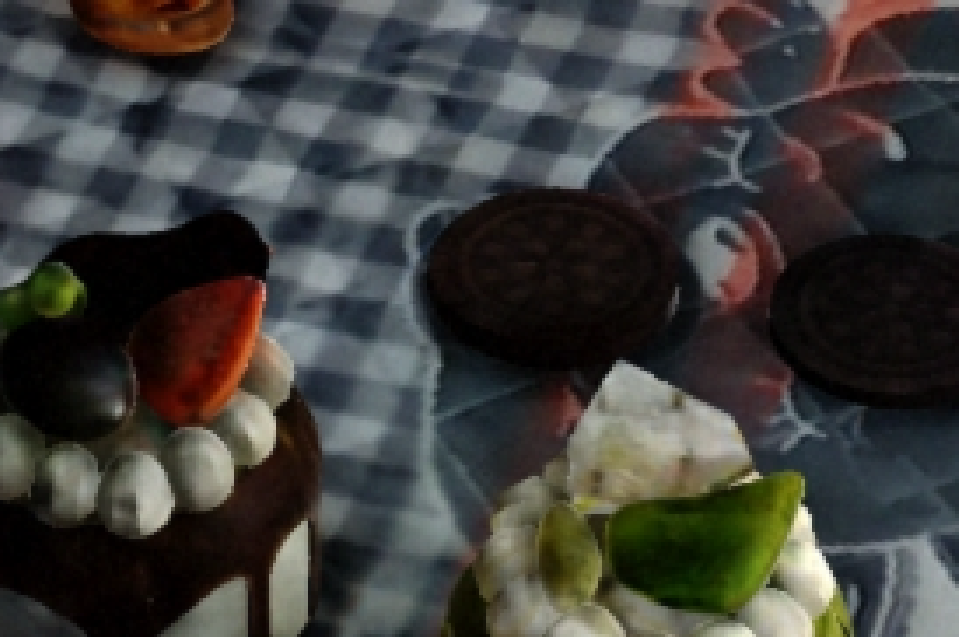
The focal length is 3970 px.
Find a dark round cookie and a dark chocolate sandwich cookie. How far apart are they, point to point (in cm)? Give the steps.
Dark round cookie: pixel (897, 330), depth: about 74.5 cm
Dark chocolate sandwich cookie: pixel (537, 260), depth: about 76.1 cm
Difference in the image plane: about 6.7 cm
Depth difference = 76.1 - 74.5 = 1.6 cm
Total distance = sqrt(difference in the image plane^2 + depth difference^2) = sqrt(6.7^2 + 1.6^2) = 6.9 cm
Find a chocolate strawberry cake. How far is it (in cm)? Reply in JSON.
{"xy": [148, 439], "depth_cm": 66.9}
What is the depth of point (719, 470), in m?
0.653
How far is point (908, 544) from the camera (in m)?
0.714
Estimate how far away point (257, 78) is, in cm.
81.3
